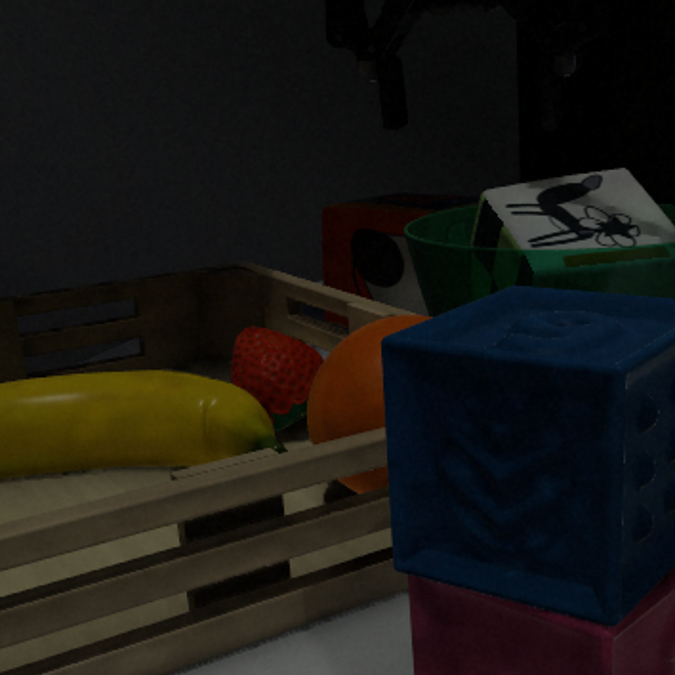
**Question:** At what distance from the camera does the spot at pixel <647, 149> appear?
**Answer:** About 1.583 metres.

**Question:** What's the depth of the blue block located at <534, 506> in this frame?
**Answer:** The camera is 0.210 metres from the blue block located at <534, 506>.

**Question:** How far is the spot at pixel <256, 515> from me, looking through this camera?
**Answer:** Maybe 0.317 metres.

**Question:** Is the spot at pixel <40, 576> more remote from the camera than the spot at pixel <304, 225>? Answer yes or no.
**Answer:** No.

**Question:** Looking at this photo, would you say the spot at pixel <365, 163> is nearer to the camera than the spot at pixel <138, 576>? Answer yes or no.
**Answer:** No.

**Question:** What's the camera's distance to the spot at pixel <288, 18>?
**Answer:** I'd estimate 1.383 metres.

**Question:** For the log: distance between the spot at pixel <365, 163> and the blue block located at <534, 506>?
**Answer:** Best guess: 1.285 metres.

